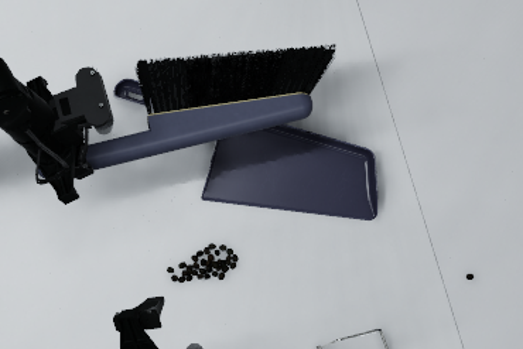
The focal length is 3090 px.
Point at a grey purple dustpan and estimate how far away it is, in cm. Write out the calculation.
Pixel: (276, 164)
Edge pixels: (212, 158), (377, 178)
Span in the image = sqrt((377 - 212)^2 + (178 - 158)^2) = 166 px
Real span: about 20.9 cm
Distance = focal length * real span / span in the image = 3090 * 20.9 / 166 = 389.0 cm
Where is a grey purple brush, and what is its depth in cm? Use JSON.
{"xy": [221, 92], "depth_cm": 374.1}
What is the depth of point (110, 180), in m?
3.903
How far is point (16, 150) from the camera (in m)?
3.908
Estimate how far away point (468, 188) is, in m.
3.907
